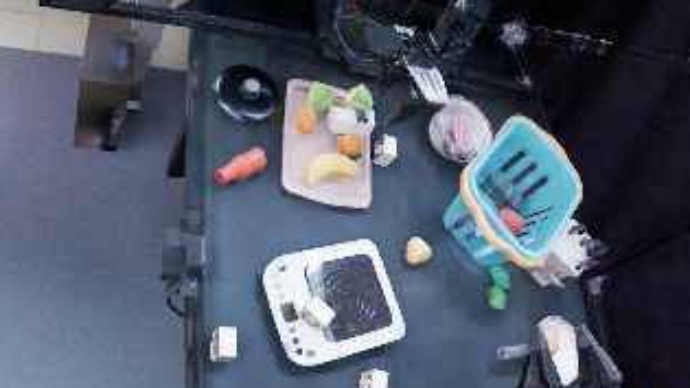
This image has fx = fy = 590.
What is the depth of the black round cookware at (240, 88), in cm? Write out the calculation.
Real size ≈ 11.5 cm
Endpoints: (222, 70), (272, 120)
Size in the image = √((272 - 222)² + (120 - 70)²) = 71 px
Depth = focal length · real size / size in the image = 590 · 11.5 / 71 = 95.6 cm
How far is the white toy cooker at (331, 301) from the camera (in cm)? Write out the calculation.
Real size ≈ 15.3 cm
Endpoints: (315, 250), (349, 354)
Size in the image = √((349 - 315)² + (354 - 250)²) = 109 px
Depth = focal length · real size / size in the image = 590 · 15.3 / 109 = 82.8 cm
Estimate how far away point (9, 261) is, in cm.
141.6
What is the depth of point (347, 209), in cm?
90.8
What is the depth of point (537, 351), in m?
0.527
